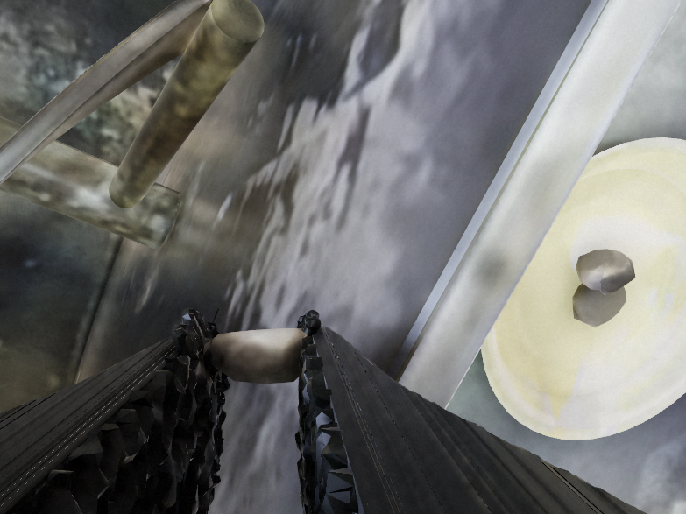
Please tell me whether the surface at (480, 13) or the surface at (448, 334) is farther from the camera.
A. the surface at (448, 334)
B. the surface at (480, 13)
B
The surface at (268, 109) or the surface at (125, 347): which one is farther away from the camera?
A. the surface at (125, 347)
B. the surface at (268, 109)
A
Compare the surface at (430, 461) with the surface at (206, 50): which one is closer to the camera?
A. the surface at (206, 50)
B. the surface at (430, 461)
B
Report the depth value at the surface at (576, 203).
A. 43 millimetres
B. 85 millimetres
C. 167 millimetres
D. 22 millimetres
C
